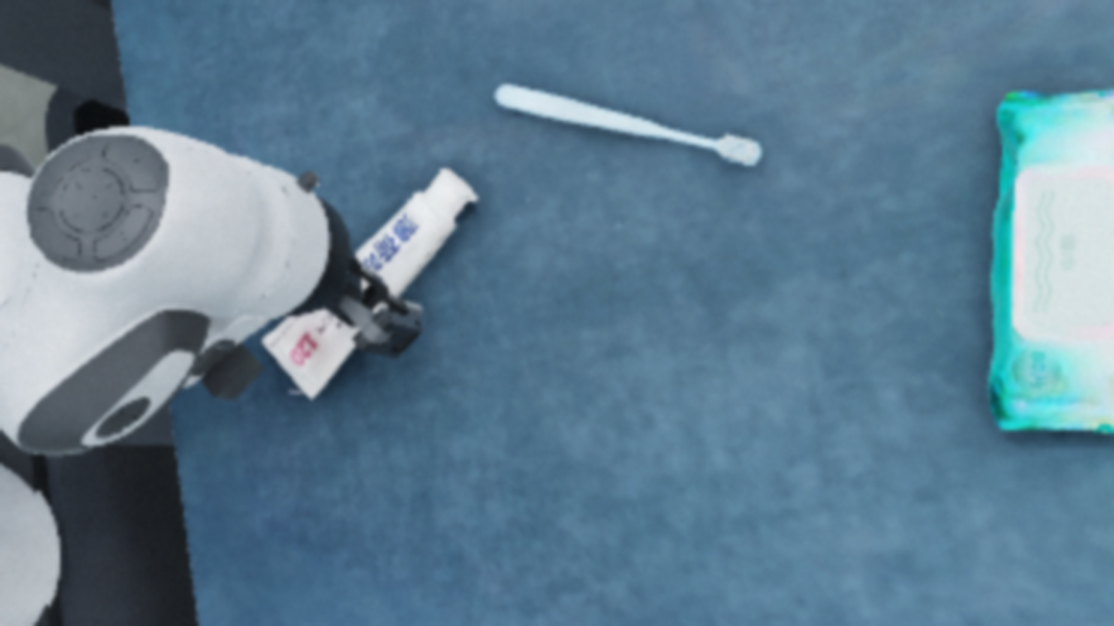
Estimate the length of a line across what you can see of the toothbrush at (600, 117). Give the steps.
Physical span ≈ 18.5 cm
Edge pixels: (497, 92), (761, 156)
Span in the image = sqrt((761 - 497)^2 + (156 - 92)^2) = 272 px
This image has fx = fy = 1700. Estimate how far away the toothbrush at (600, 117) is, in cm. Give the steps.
Distance = focal length * physical span / span in the image = 1700 * 18.5 / 272 = 115.6 cm
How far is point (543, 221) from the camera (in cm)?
112.7
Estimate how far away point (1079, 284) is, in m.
0.979
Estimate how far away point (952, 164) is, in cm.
106.5
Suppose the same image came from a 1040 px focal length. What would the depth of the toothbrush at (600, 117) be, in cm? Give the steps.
Distance = focal length * physical span / span in the image = 1040 * 18.5 / 272 = 70.7 cm
